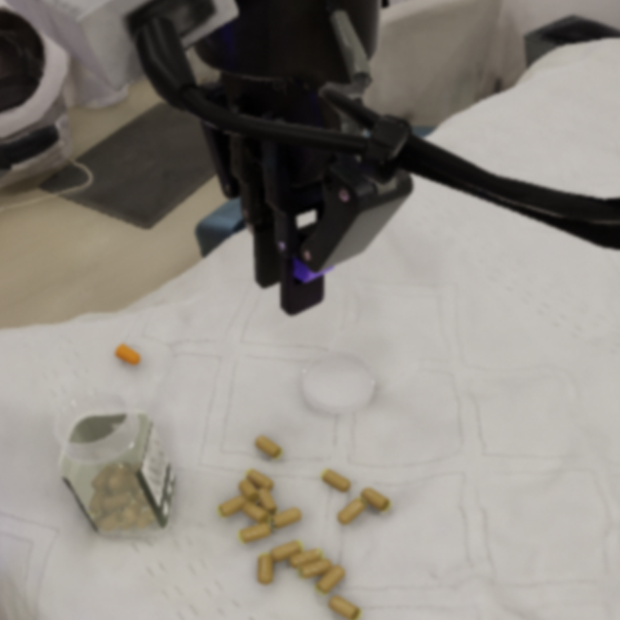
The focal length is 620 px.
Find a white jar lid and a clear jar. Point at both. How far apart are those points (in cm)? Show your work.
White jar lid: pixel (346, 390), depth ≈ 56.6 cm
Clear jar: pixel (107, 443), depth ≈ 42.6 cm
Difference across the image ≈ 18.3 cm
Depth difference = 56.6 - 42.6 = 14.0 cm
Total distance = sqrt(difference across the image^2 + depth difference^2) = sqrt(18.3^2 + 14.0^2) = 23.0 cm
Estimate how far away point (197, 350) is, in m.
0.617
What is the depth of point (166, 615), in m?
0.408
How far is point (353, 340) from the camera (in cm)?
61.3
